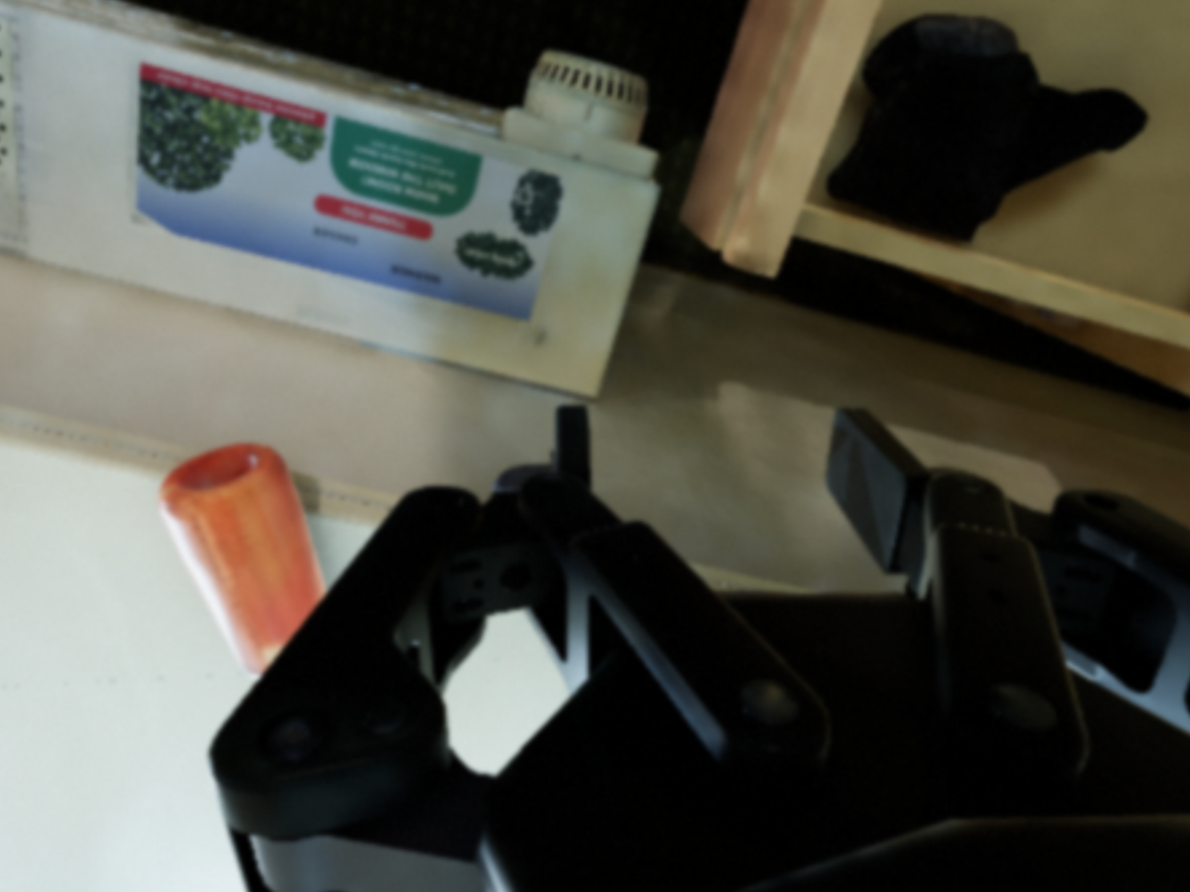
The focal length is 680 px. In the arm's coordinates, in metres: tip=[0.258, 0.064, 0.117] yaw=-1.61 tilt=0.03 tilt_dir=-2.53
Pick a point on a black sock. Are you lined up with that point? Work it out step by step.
Black sock: pixel (984, 90)
Spot straight below the gripper: (632, 266)
Error right in the picture ≈ 0.166 m
Error up in the picture ≈ 0.083 m
Picture right, in the arm's axes = (cos(yaw), sin(yaw)) = (cos(-1.61), sin(-1.61)) = (-0.039, -0.999)
Picture up, in the arm's axes = (-sin(yaw), cos(yaw)) = (0.999, -0.039)
Move = error right · picture right + error up · picture up = 0.166 · (-0.039, -0.999) + 0.083 · (0.999, -0.039) = (0.076, -0.169) m
New position = tip + move = (0.258, 0.064) + (0.076, -0.169) = (0.334, -0.105) m
Distance to move = √(0.076² + (-0.169)²) = 0.185 m
Lined up (within 0.02 m)? 0.185 ≥ 0.02, so no
